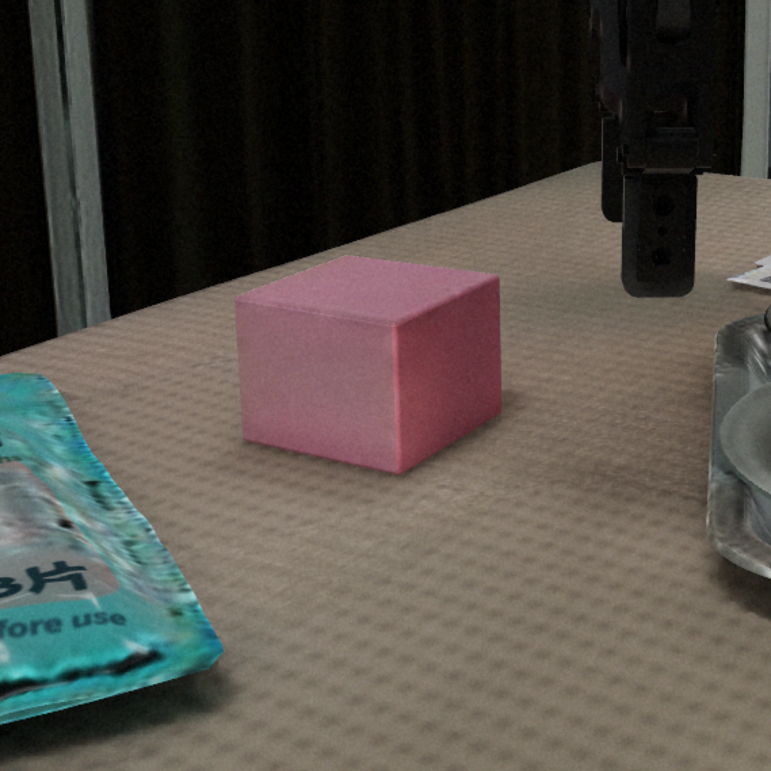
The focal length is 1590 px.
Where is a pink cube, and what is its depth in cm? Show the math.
Position in the image: (424, 380)
Edge pixels: (238, 365), (501, 365)
Size in pixels = 501 - 238 = 263 px
Real size ~ 9.8 cm
Depth = focal length * real size / size in pixels = 1590 * 9.8 / 263 = 59.2 cm
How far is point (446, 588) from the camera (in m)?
0.474
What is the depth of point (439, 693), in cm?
41.5
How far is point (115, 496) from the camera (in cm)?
51.1
